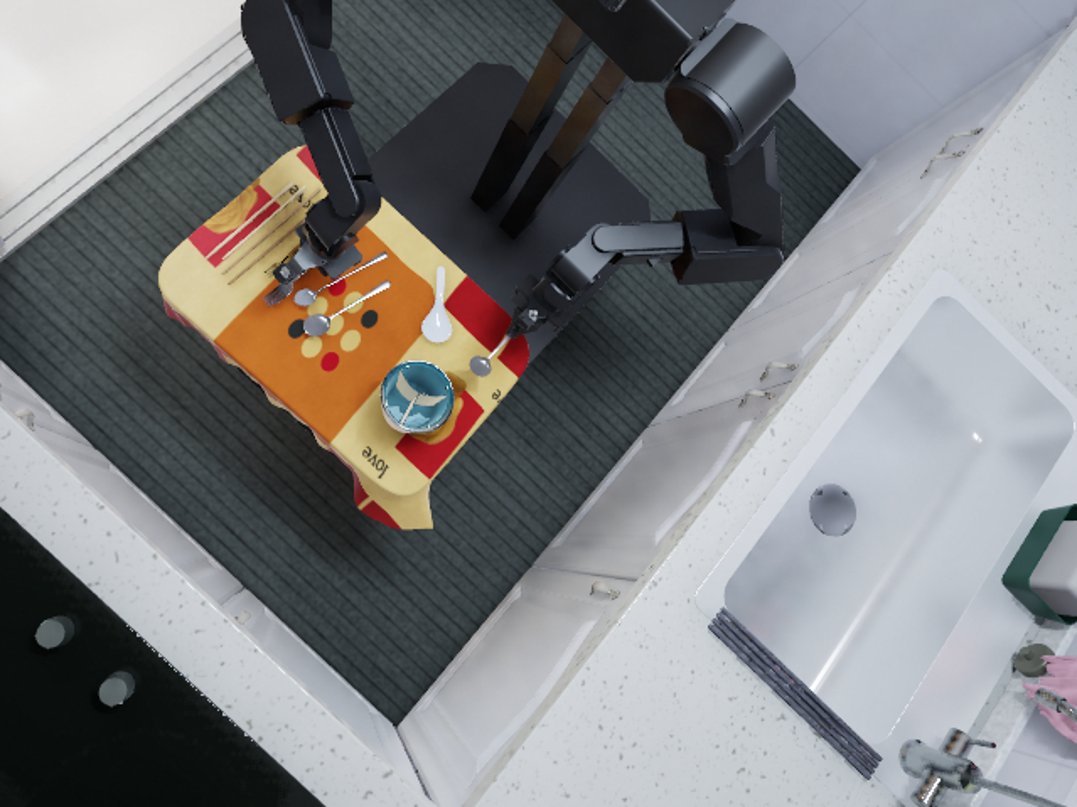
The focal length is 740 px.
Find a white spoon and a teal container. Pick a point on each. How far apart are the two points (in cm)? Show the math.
White spoon: at (437, 324), depth ≈ 139.5 cm
Teal container: at (417, 379), depth ≈ 133.4 cm
Difference across the image ≈ 11.2 cm
Depth difference = 139.5 - 133.4 = 6.1 cm
Total distance = sqrt(difference across the image^2 + depth difference^2) = sqrt(11.2^2 + 6.1^2) = 12.8 cm
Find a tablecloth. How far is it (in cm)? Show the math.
Pixel: (342, 363)
Opposite edges: (228, 204), (465, 442)
Size in the image = sqrt((465 - 228)^2 + (442 - 204)^2) = 336 px
Physical size ≈ 61.5 cm
Depth = focal length * physical size / size in the image = 740 * 61.5 / 336 = 135.4 cm
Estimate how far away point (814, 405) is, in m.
1.227
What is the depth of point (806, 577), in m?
1.378
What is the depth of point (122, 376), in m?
1.775
